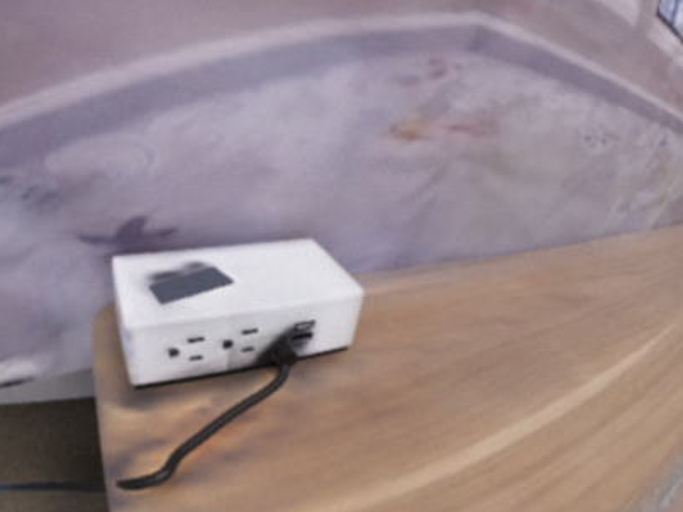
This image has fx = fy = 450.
foreground pick, the white power outlet box at column 194, row 312 vs pixel column 160, row 465 = Pixel column 160, row 465
pixel column 224, row 394 z distance from camera = 9.3 in
pixel column 610, row 26 camera distance = 13.7 in
distance camera to pixel column 104, row 43 = 7.6 in
